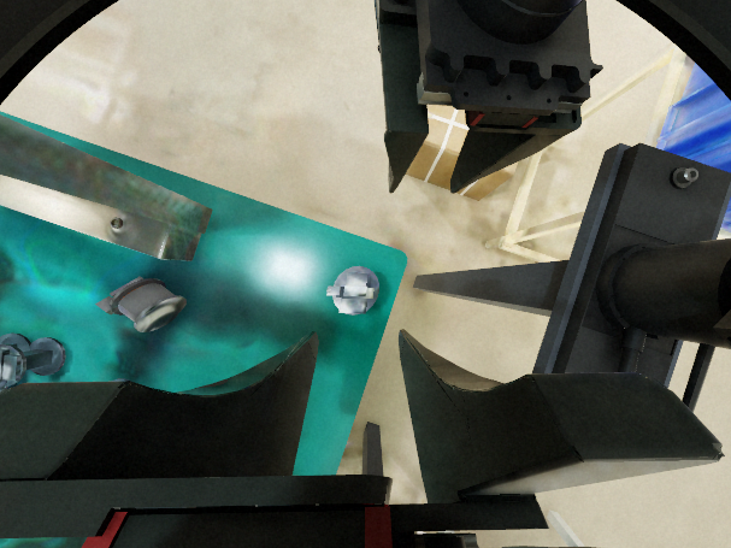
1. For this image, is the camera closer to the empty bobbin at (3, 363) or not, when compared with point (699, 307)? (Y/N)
N
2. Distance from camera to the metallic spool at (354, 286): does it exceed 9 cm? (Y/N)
Y
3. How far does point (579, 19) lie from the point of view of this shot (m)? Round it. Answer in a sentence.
Looking through the camera, point (579, 19) is about 0.10 m away.
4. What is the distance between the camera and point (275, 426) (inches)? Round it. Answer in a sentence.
Point (275, 426) has a depth from the camera of 3 in.
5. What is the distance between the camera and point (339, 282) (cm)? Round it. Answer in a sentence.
From the viewpoint of this photo, point (339, 282) is 16 cm away.
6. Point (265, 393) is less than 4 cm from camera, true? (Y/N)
N
